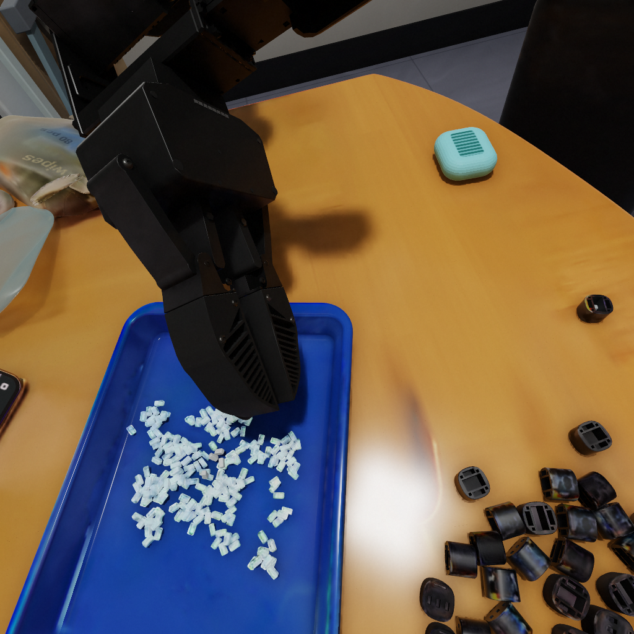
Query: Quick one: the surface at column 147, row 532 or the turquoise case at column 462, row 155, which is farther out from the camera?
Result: turquoise case at column 462, row 155
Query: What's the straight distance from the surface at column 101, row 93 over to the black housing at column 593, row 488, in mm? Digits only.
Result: 324
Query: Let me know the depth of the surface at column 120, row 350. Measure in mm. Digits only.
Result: 259
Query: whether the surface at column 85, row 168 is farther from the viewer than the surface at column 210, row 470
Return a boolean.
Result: false
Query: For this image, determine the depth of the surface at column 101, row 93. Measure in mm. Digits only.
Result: 196
